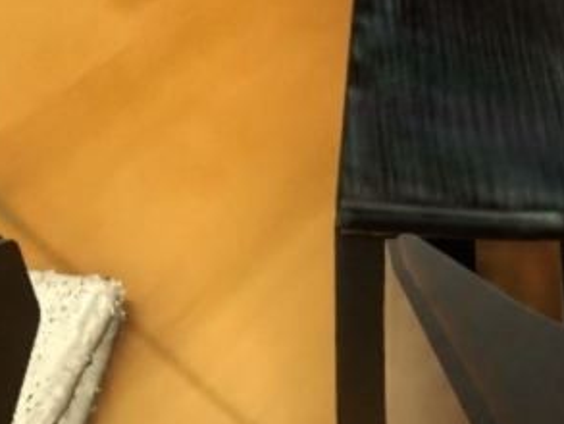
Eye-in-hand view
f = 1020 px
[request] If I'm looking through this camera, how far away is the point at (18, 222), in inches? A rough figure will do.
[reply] 12 inches
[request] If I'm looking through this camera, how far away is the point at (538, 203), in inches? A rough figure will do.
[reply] 5 inches
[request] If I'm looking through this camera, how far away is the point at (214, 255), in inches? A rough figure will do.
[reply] 12 inches
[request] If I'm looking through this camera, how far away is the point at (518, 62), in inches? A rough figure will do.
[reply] 6 inches
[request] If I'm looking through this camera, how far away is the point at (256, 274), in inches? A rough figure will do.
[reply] 11 inches
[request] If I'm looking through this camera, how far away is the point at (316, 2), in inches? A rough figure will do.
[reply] 14 inches
